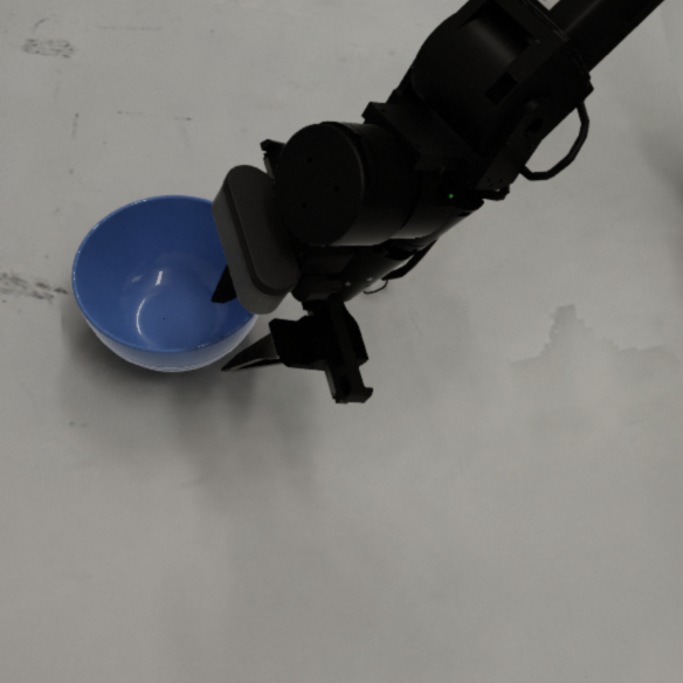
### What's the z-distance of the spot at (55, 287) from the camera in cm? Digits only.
101.8

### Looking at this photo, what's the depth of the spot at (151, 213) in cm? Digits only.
99.3

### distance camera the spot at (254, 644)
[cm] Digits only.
87.2

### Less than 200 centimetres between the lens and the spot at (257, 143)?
yes

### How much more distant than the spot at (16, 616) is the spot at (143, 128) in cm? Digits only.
22.8

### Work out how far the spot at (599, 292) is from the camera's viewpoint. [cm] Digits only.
103.2

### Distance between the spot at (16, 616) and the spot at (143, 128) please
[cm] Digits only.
40.4

